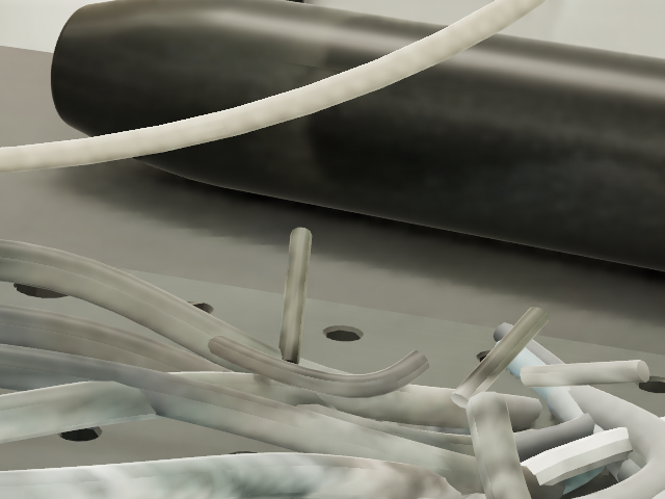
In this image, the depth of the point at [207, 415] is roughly 31 cm.
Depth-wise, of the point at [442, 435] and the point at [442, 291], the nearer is the point at [442, 435].
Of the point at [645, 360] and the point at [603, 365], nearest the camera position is the point at [603, 365].
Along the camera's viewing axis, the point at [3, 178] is 51 cm out.
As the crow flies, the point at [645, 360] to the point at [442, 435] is 7 cm.
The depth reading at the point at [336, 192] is 49 cm.
